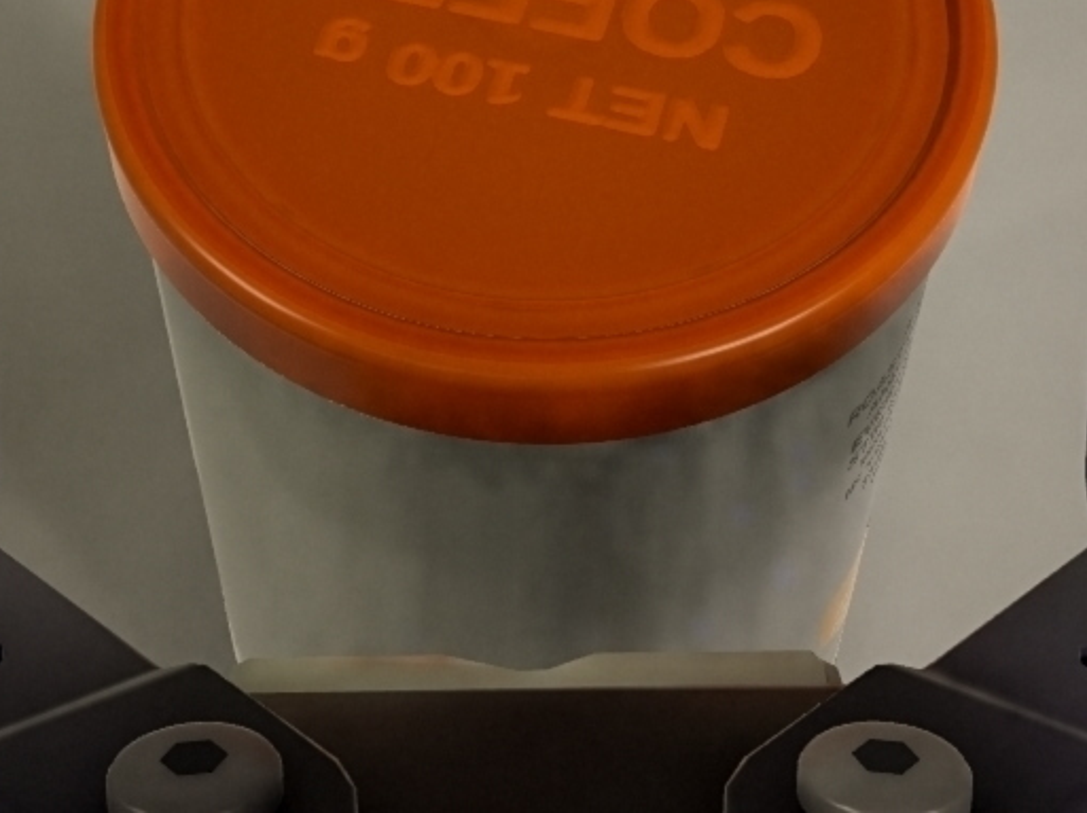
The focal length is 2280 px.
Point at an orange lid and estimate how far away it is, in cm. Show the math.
Position in the image: (530, 125)
Edges: (93, 76), (997, 76)
Apparent size = 997 − 93 = 904 px
Real size ≈ 7.3 cm
Depth = focal length × real size / apparent size = 2280 × 7.3 / 904 = 18.4 cm
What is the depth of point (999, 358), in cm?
32.7
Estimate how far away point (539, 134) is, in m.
0.183
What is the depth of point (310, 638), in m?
0.219
